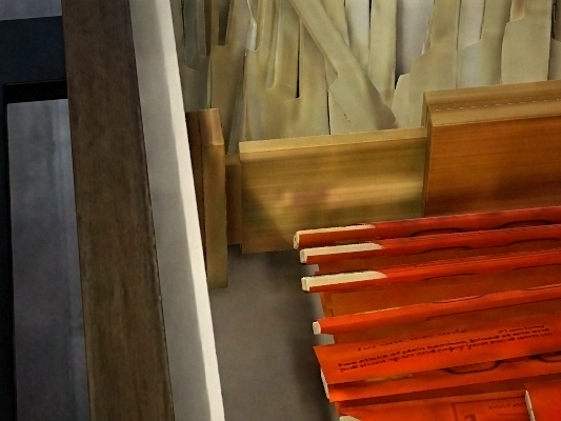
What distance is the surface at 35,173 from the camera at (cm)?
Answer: About 160.8 cm.
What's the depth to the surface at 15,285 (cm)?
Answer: About 151.6 cm.
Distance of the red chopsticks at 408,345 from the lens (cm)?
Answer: About 52.5 cm.
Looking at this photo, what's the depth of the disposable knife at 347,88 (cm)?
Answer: About 61.7 cm.
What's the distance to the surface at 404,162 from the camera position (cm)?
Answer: About 54.9 cm.
